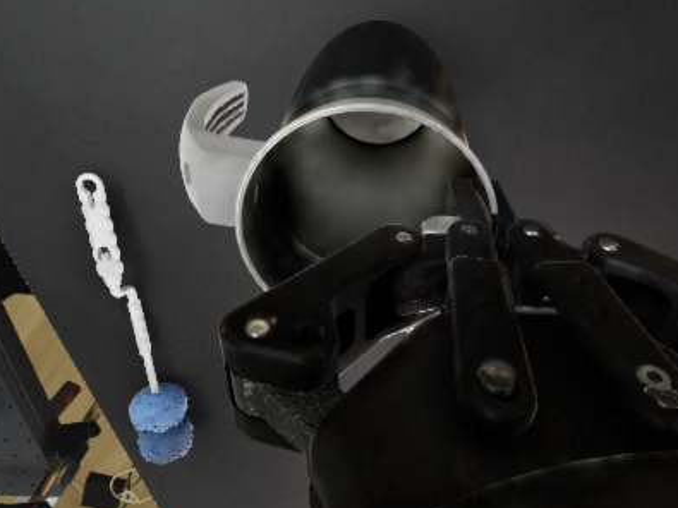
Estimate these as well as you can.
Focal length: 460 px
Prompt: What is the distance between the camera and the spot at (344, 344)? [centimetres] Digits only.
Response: 11.4

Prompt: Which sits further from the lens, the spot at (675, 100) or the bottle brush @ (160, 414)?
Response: bottle brush @ (160, 414)

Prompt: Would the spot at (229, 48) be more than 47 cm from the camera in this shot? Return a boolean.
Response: False

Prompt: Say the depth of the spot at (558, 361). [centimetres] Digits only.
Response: 8.4

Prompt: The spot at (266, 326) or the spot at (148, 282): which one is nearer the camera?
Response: spot at (266, 326)

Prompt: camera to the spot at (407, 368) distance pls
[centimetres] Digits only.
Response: 8.4

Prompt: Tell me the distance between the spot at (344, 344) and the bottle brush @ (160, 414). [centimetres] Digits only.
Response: 47.6

